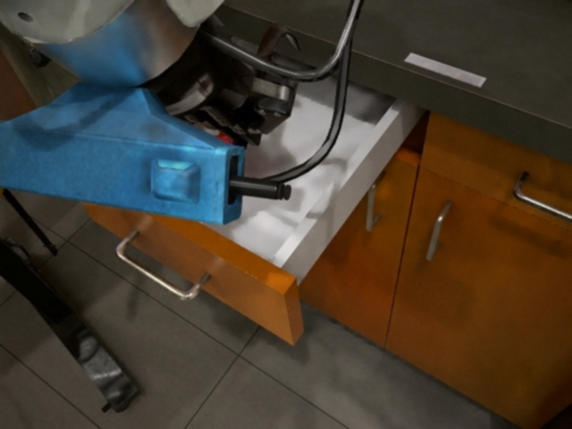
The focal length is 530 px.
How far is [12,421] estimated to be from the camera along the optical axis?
3.950 ft

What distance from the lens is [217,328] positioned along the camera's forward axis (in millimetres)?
1293

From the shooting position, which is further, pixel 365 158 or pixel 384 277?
pixel 384 277

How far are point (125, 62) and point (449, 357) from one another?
34.54 inches

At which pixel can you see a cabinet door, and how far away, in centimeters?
(497, 265), 68.7 centimeters

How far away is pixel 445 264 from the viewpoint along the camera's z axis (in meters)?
0.754

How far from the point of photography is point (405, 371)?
3.923ft

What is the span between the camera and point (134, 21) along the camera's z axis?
8.84 inches

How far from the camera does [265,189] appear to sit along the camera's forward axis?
0.241m

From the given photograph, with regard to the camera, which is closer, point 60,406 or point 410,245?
point 410,245

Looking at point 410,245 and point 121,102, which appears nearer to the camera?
point 121,102

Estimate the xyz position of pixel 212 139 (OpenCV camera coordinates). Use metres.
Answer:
(-0.035, -0.035, 0.250)

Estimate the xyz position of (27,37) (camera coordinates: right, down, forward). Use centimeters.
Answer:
(-11.1, -7.6, 22.8)

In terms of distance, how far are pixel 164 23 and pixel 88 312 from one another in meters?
1.240

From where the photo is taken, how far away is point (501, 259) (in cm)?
67.2

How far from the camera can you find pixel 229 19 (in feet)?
1.979

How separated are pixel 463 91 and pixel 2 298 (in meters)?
1.322

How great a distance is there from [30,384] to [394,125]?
3.622 feet
